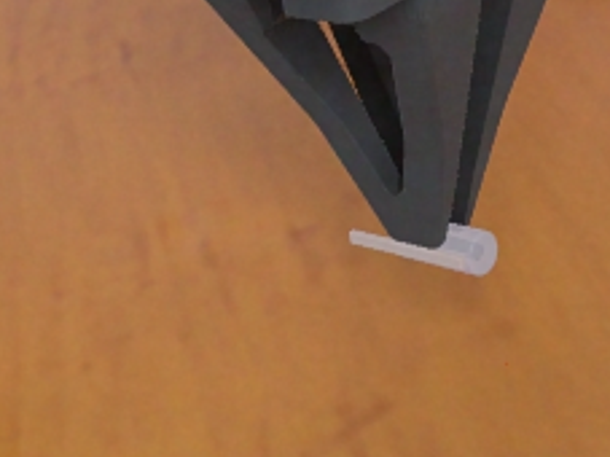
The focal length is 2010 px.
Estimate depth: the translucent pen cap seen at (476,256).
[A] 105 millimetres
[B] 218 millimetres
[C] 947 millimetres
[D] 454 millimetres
D
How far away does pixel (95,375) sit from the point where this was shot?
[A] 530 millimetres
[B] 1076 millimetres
A
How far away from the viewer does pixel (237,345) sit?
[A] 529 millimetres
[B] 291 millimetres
A
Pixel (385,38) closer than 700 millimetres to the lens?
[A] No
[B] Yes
B
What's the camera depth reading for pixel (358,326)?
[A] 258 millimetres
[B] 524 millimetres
B
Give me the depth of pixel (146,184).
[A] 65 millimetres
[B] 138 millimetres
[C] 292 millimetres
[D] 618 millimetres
D
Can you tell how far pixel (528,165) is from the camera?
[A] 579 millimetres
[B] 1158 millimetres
A
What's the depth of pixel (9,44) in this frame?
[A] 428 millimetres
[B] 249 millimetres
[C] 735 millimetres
C
